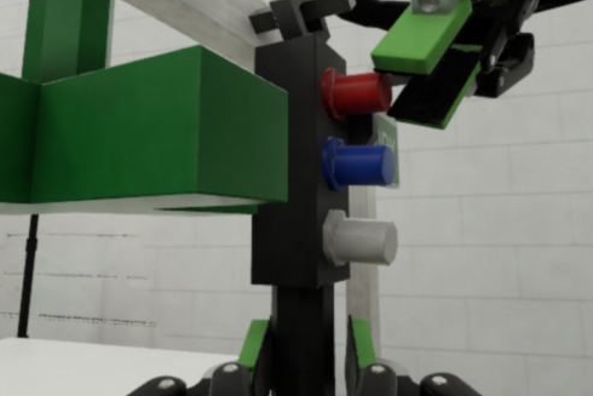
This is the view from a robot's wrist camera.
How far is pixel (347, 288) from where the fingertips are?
14.7 cm
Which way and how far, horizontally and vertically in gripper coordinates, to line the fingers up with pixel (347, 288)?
2.3 cm right / 2.7 cm down
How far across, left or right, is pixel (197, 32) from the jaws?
5.0 cm left
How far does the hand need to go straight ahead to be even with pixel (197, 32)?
1.3 cm
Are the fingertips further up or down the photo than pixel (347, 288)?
down
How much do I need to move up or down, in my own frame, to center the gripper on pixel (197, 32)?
13.5 cm up
